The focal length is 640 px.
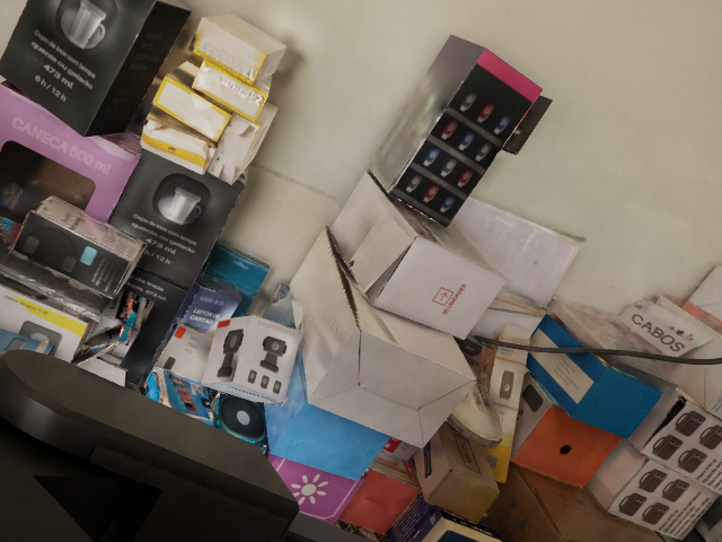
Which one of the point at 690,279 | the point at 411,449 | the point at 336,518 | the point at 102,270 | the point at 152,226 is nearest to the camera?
the point at 102,270

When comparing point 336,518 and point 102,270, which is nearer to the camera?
point 102,270

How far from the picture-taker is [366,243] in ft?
2.55

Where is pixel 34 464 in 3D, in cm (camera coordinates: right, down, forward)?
(-13.4, 7.9, 25.7)

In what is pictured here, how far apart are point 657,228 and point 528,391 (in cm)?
34.7

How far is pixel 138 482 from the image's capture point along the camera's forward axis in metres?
0.33

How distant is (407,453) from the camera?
2.942ft

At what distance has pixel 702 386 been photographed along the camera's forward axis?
939mm

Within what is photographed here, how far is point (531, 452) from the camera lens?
944 mm

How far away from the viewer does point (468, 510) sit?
32.82 inches

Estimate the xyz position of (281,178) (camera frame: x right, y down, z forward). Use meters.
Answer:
(-0.113, -0.130, 0.900)

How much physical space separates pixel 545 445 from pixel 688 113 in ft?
1.77

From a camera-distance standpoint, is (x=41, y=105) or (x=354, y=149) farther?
(x=354, y=149)

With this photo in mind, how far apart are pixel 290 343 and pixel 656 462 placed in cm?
57.7

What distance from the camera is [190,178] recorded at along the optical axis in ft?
2.50

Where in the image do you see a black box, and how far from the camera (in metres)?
(472,89), 0.755 metres

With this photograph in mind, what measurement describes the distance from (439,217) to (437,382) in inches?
8.60

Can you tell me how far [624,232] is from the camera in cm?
104.0
